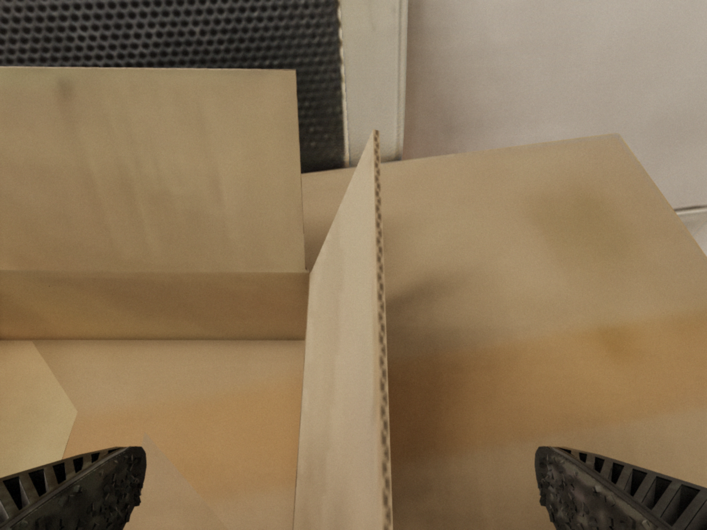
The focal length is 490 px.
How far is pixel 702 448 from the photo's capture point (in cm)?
27.8

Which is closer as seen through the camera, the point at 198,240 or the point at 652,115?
the point at 198,240

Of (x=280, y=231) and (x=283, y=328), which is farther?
(x=283, y=328)

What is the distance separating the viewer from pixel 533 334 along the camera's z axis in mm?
317

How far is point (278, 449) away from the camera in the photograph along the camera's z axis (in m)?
0.277

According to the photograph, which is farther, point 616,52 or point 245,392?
point 616,52

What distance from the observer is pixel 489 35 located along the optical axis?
48.9 centimetres

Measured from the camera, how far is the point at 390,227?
0.365 metres

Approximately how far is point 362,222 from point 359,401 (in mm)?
59

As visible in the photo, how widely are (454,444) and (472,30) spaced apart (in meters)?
0.396

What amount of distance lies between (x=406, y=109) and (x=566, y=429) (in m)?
0.383

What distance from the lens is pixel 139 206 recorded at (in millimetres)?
225

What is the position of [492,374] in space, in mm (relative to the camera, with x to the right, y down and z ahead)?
(86, 67, 302)

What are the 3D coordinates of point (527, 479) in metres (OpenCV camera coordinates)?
(0.096, 0.118, 0.268)

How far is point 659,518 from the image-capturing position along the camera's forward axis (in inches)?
2.55

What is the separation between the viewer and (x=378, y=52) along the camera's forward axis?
0.352 m

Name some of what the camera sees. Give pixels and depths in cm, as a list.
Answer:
- cardboard box (98, 227): 23.2 cm

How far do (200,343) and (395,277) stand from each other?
137 mm
